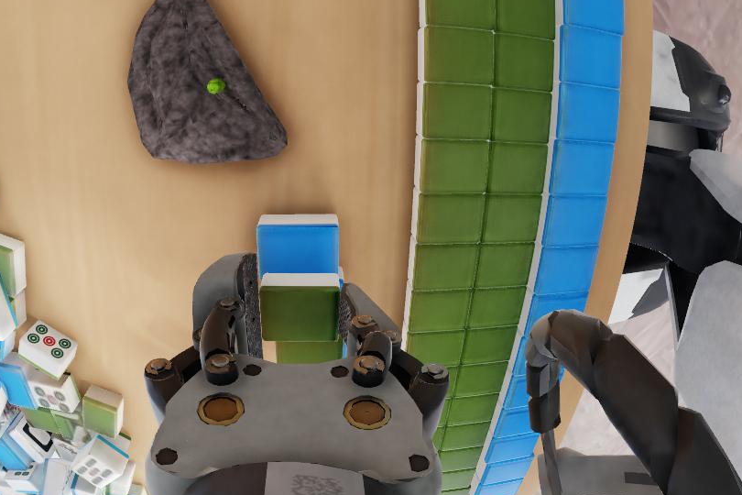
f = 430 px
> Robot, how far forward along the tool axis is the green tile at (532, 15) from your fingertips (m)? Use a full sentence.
The approach-axis offset between the TCP and the green tile at (532, 15) is 0.024 m.
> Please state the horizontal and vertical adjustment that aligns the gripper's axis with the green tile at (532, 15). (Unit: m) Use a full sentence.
Along its own axes, the gripper should go toward the green tile at (532, 15) by 0.119 m to the right and 0.140 m up.
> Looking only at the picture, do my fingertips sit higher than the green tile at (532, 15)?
No.
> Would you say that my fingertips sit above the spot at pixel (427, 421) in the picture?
Yes.
